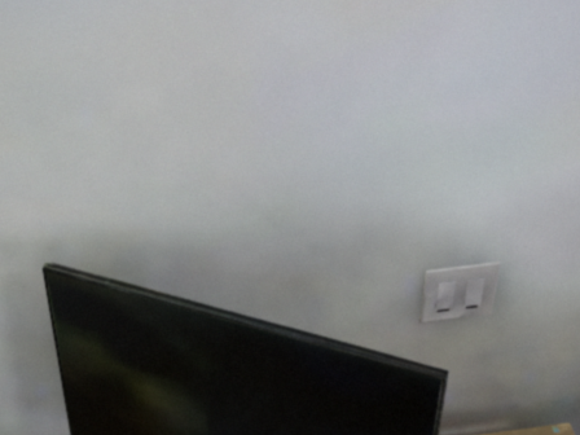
[request] Depth-wise, which is further back, the point at x=343, y=363 or the point at x=11, y=382? Use a full sentence.
[reply] As for the point at x=343, y=363 and the point at x=11, y=382, the farther away is the point at x=11, y=382.
[request] Please report the distance between the lens and the point at x=110, y=379. [centimetres] Use a full sentence.
[reply] In camera coordinates, the point at x=110, y=379 has a depth of 140 cm.
[request] whether the point at x=500, y=162 is farther from the viewer than the point at x=39, y=93
Reply YES or NO.
[reply] YES
[request] How far is the point at x=149, y=321 from me, looking through this camera in centimetres? Use a full sentence.
[reply] The z-distance from the camera to the point at x=149, y=321 is 130 cm.
